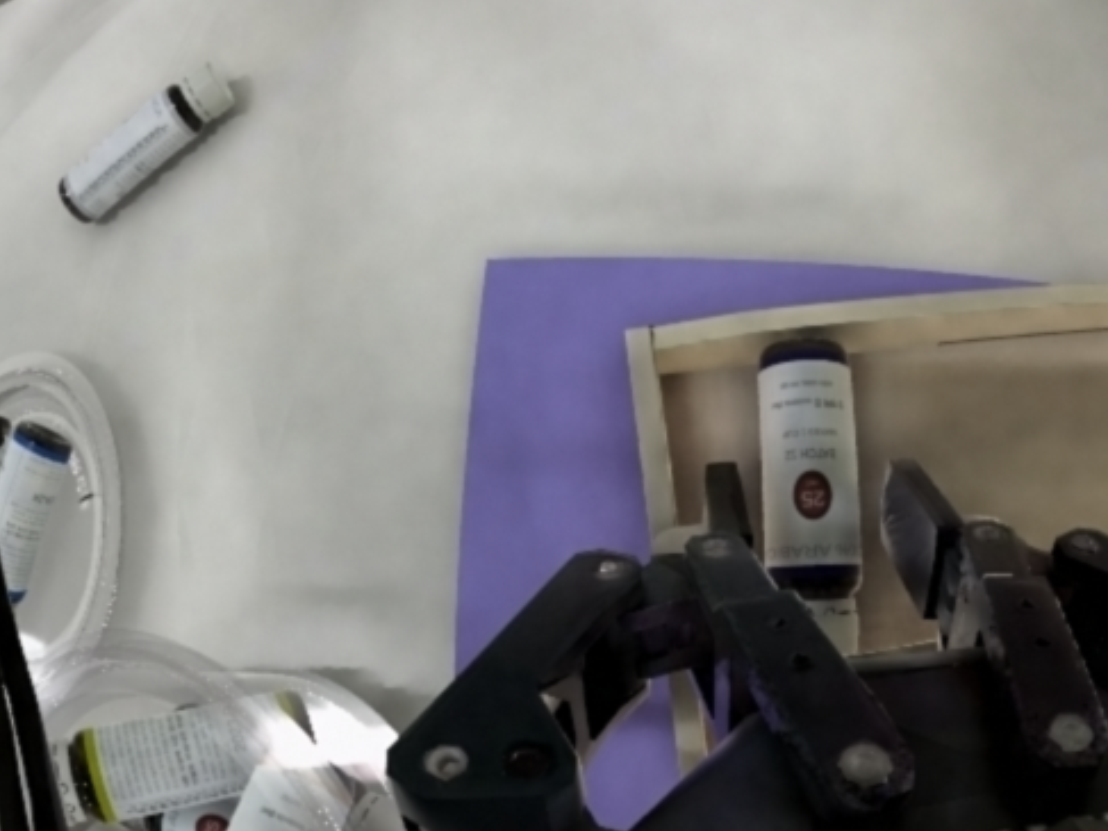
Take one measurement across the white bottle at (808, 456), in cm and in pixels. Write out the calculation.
True size: about 6.4 cm
Opposite edges: (804, 337), (814, 600)
Size in the image = sqrt((814 - 804)^2 + (600 - 337)^2) = 263 px
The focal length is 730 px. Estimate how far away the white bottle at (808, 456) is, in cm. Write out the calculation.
Depth = focal length * true size / size in the image = 730 * 6.4 / 263 = 17.8 cm
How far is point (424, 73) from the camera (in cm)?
22.7
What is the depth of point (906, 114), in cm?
21.8
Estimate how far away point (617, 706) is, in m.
0.12
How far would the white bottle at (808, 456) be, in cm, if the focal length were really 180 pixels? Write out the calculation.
Depth = focal length * true size / size in the image = 180 * 6.4 / 263 = 4.4 cm
